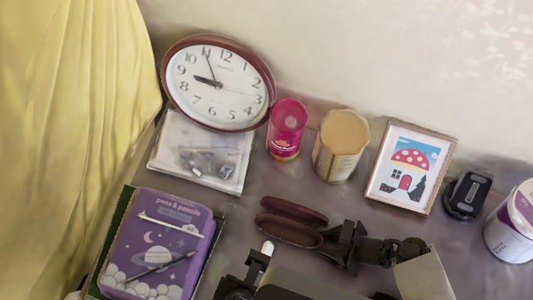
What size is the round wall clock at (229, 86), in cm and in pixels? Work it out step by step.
True span ≈ 26.0 cm
Opposite edges: (161, 64), (274, 101)
Apparent span = √((274 − 161)² + (101 − 64)²) = 119 px
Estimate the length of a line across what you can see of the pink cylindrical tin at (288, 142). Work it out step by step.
True span ≈ 7.9 cm
Opposite edges: (266, 139), (301, 145)
Apparent span = √((301 − 266)² + (145 − 139)²) = 36 px
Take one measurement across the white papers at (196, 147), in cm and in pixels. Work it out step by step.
True span ≈ 19.5 cm
Opposite edges: (158, 137), (240, 160)
Apparent span = √((240 − 158)² + (160 − 137)²) = 85 px
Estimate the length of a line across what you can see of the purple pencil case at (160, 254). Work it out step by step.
True span ≈ 18.8 cm
Opposite edges: (114, 238), (200, 269)
Apparent span = √((200 − 114)² + (269 − 238)²) = 91 px
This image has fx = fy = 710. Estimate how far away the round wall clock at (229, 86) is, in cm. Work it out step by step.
Distance = focal length × true span / apparent span = 710 × 26.0 / 119 = 155.1 cm
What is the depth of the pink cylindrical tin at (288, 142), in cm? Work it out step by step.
Distance = focal length × true span / apparent span = 710 × 7.9 / 36 = 155.8 cm
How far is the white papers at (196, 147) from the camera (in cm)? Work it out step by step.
Distance = focal length × true span / apparent span = 710 × 19.5 / 85 = 162.9 cm
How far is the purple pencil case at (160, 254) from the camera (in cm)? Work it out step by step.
Distance = focal length × true span / apparent span = 710 × 18.8 / 91 = 146.7 cm
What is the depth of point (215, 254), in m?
1.532
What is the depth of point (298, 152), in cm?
164.5
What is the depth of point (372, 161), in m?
1.654
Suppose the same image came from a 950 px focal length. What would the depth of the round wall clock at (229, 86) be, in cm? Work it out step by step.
Distance = focal length × true span / apparent span = 950 × 26.0 / 119 = 207.6 cm
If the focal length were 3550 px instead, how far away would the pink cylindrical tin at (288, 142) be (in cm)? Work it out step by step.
Distance = focal length × true span / apparent span = 3550 × 7.9 / 36 = 779.0 cm
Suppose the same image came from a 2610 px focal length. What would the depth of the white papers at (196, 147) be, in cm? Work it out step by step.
Distance = focal length × true span / apparent span = 2610 × 19.5 / 85 = 598.8 cm
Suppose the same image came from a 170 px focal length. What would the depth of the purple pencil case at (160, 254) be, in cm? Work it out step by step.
Distance = focal length × true span / apparent span = 170 × 18.8 / 91 = 35.1 cm
